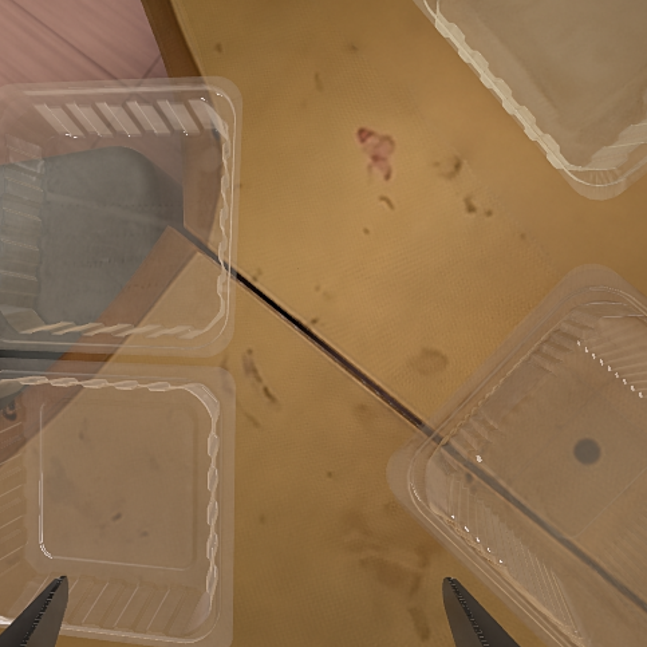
**Is the closed round-cornered container seen at (553,436) left or right of the gripper, and by how much? Roughly is fine.**
right by 8 cm

**What's the left-right separation from the fingertips to the clear plastic container seen at (134,512)? Roughly is fine.**
left by 5 cm

**up or down, tool frame, gripper line to the closed round-cornered container seen at (553,436), how far
Roughly is fine.**
up by 2 cm

**Along the approach vector, what's the offset from the TCP to the closed round-cornered container seen at (553,436)? Roughly is fine.**
around 3 cm

**After going 5 cm forward, am I still short of the clear plastic container seen at (134,512)? (Y/N)**
Y

